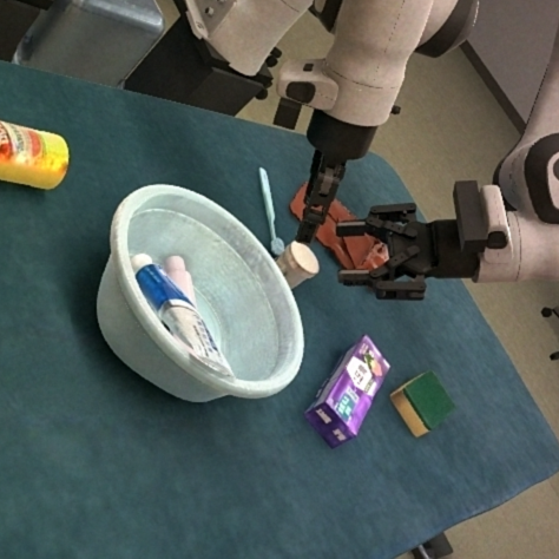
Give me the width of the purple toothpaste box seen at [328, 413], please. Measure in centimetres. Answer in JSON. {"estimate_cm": 6.5}
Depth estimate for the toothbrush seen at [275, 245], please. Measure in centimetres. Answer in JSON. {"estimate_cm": 112.1}
